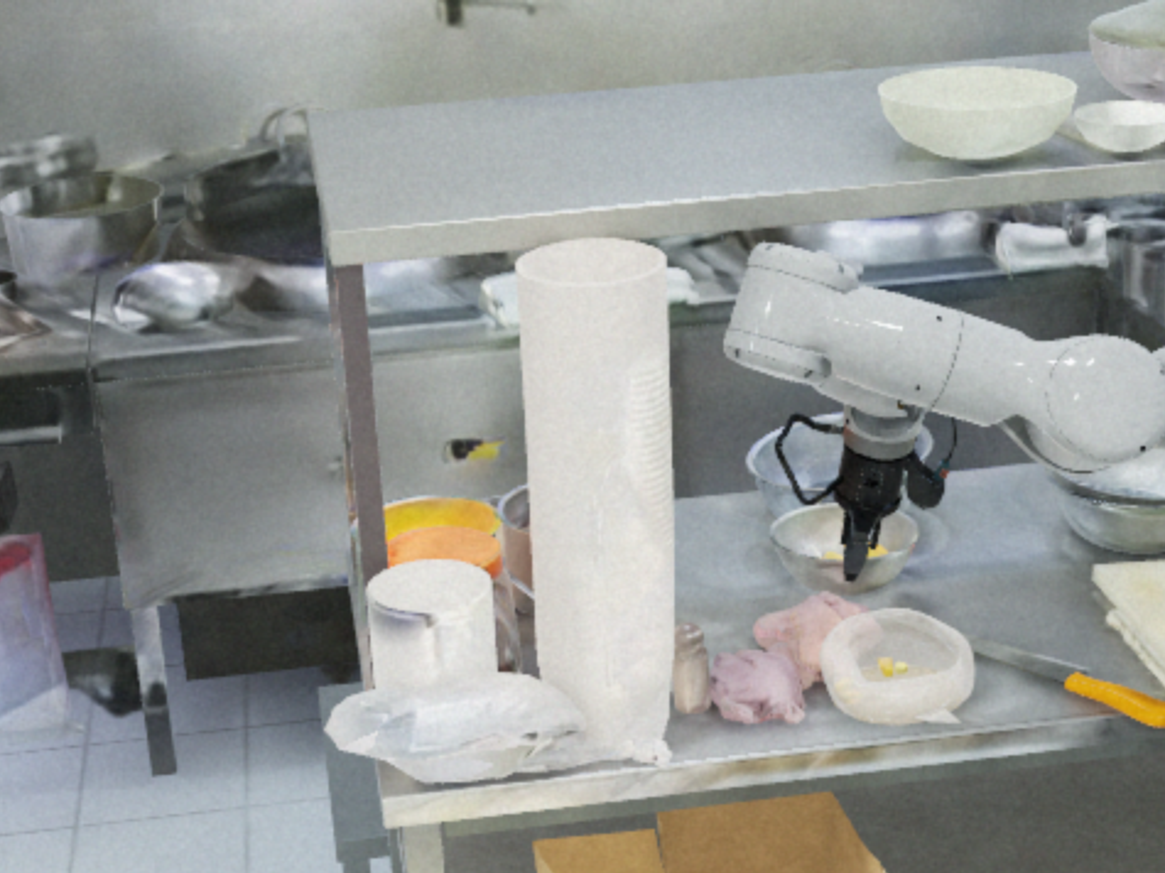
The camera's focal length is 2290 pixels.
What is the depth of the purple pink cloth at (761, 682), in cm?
262.3
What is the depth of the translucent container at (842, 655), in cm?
241.1
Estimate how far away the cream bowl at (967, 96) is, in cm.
232.7
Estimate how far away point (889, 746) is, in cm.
238.3
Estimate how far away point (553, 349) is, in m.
2.187
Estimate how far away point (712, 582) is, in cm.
276.1
